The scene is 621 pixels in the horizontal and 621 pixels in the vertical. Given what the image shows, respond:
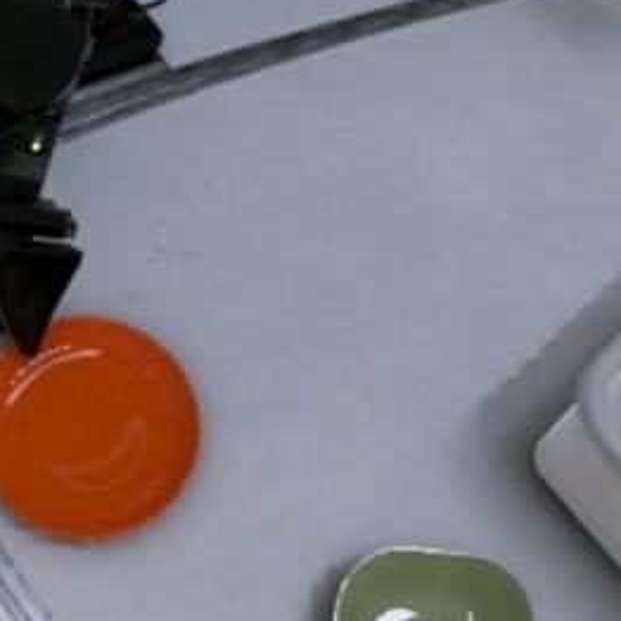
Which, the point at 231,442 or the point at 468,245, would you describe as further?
the point at 468,245

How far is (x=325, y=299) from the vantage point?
22.63 inches

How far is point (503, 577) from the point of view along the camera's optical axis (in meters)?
0.467

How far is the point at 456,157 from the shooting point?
69.9cm

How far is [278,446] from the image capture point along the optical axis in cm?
50.5

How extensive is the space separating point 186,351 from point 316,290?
0.394 ft

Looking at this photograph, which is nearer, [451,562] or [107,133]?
[451,562]

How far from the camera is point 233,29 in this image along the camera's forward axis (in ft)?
2.238

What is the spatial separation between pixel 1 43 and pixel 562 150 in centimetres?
62.5

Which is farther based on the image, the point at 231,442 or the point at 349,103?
the point at 349,103

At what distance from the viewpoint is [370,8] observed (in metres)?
0.765

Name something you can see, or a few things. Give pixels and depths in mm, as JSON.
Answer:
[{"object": "green square dish", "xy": [404, 615], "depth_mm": 466}, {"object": "orange round plate", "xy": [88, 382], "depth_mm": 480}]

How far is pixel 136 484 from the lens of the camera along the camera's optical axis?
0.457 m

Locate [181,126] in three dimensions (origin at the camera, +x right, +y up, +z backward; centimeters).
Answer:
(-11.5, 15.9, -61.5)

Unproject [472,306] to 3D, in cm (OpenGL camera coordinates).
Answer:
(14.0, 0.3, -61.5)

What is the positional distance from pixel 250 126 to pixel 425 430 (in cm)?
30.9

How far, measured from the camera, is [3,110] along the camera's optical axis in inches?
14.87

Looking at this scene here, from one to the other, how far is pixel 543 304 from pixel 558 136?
0.791 ft
